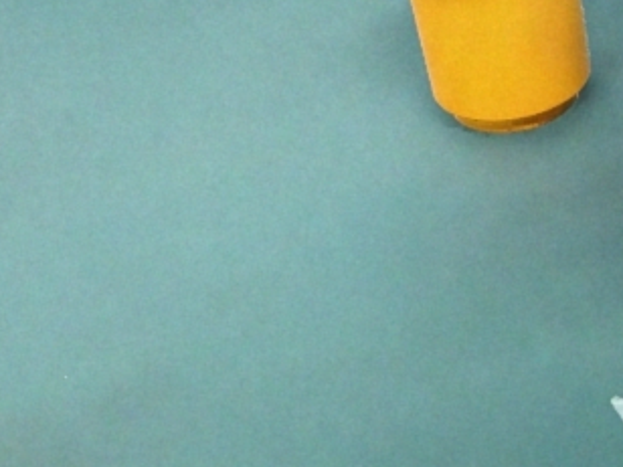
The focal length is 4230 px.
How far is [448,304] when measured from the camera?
1218 mm

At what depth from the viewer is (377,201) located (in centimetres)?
127.2

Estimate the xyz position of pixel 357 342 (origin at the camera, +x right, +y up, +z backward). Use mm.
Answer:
(13, -31, -1211)

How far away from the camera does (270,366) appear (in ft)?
3.965

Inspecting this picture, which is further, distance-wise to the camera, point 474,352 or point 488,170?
point 488,170

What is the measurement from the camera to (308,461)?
116.6 centimetres

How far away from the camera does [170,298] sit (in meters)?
1.248

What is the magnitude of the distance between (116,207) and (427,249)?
10.9 cm

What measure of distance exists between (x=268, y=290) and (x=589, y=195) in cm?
10.0

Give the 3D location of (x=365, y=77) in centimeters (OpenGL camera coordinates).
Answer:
(1.7, 4.9, -133.4)

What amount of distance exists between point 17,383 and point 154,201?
0.313 ft

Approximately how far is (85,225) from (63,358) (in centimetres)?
7.1

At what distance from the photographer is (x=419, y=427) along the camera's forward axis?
117.0 centimetres

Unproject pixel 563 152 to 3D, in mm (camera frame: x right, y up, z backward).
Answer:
(76, 24, -1275)

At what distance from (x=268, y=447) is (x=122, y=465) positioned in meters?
0.041

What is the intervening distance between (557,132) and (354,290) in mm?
93

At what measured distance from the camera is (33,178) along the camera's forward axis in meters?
1.320

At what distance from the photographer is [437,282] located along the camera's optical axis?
122.9 centimetres

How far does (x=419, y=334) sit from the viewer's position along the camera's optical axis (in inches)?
47.56
